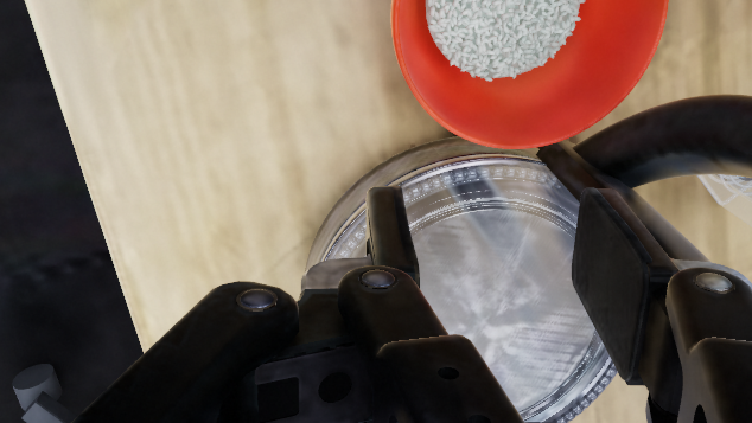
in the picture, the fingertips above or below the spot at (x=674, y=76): below
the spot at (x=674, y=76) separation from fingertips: 261 mm
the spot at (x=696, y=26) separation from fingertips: 264 mm
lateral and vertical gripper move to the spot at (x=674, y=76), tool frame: 128 mm right / 30 mm down
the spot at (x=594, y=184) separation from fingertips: 165 mm
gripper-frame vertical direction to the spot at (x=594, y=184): down
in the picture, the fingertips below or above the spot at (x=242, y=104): below
